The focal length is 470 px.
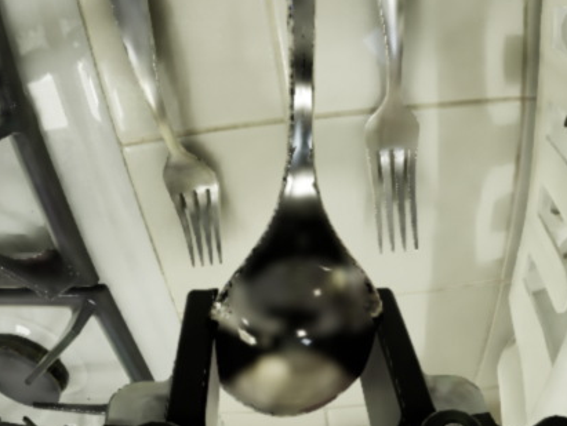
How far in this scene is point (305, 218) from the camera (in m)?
0.086

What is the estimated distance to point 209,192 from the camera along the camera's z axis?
0.727ft

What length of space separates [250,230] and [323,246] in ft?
0.489

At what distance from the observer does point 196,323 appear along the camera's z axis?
0.307 ft

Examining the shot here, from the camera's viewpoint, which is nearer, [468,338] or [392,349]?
[392,349]

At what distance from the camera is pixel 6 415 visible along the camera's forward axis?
0.405 metres

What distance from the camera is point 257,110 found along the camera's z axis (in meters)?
0.199

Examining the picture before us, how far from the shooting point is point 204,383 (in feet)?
0.263

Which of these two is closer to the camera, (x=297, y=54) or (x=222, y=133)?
(x=297, y=54)

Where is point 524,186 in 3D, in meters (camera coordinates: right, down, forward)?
(0.124, -0.013, 0.217)

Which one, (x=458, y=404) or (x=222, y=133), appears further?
(x=222, y=133)

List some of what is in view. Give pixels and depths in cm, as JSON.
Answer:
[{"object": "silver spoon", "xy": [326, 316], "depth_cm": 8.5}]

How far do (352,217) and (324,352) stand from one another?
14.5 cm

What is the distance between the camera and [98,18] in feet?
0.573

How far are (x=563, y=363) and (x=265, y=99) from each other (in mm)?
154

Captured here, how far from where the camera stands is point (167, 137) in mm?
193

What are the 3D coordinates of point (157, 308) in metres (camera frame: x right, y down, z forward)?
(-0.077, 0.059, 0.278)

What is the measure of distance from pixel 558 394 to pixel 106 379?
358mm
